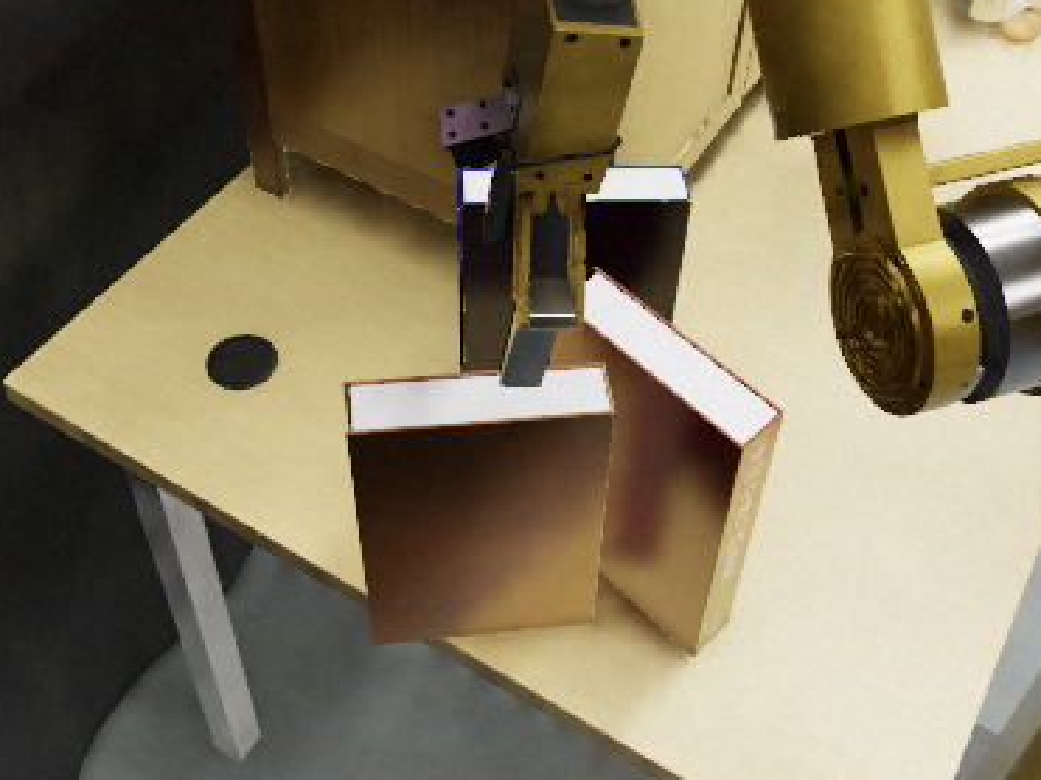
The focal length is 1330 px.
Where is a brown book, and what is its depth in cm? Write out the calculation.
Pixel: (444, 551)
Endpoints: (356, 513), (605, 494)
Span in pixels = √((605 - 356)² + (513 - 494)²) = 250 px
Physical span ≈ 15.7 cm
Depth = focal length · physical span / span in pixels = 1330 · 15.7 / 250 = 83.5 cm
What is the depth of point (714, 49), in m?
1.13
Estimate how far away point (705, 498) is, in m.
0.83
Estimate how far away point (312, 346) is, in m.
1.13
